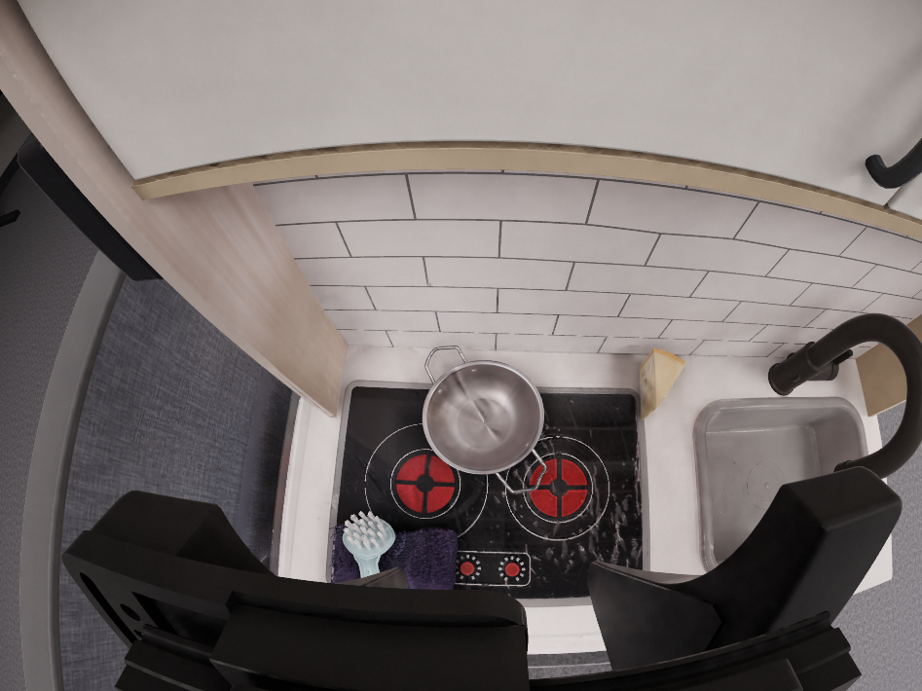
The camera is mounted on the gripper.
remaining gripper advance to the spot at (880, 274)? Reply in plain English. Projected onto the approach axis, the distance from the fingertips to the spot at (880, 274) comes to 0.144 m.
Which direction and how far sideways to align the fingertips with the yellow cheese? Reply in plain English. In the left-right direction, the yellow cheese is displaced from the claw by 0.142 m right.
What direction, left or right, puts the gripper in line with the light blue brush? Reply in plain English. In this image, the light blue brush sits on the gripper's left.
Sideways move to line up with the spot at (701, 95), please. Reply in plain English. Measured sideways from the fingers, the position of the spot at (701, 95) is 0.054 m right.
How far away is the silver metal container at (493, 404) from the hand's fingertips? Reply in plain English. The gap from the gripper tips to the silver metal container is around 0.243 m.
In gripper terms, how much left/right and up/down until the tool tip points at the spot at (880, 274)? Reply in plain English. The gripper is lined up with the spot at (880, 274) once it moves 0.320 m right and 0.098 m up.
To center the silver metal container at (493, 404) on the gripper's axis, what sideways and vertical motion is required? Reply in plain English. The alignment correction needed for the silver metal container at (493, 404) in the gripper's own frame is 0.004 m right and 0.052 m down.
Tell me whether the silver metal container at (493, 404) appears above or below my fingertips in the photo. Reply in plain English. In the photo, the silver metal container at (493, 404) is above the fingertips.
